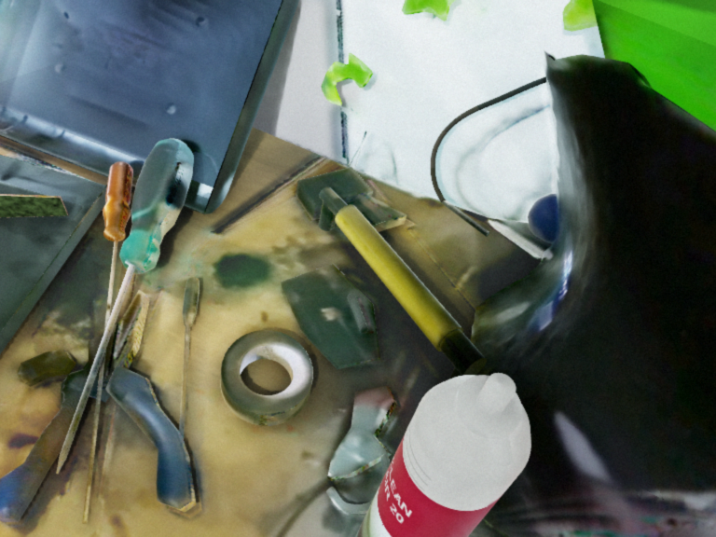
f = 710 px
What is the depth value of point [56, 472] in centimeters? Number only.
43.3

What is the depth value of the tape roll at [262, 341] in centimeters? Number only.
50.5

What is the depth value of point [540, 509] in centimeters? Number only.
44.4

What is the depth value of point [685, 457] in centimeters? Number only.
42.7

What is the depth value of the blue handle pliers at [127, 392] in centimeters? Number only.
46.9

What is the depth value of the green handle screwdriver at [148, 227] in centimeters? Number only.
52.6

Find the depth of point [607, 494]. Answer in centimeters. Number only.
43.2

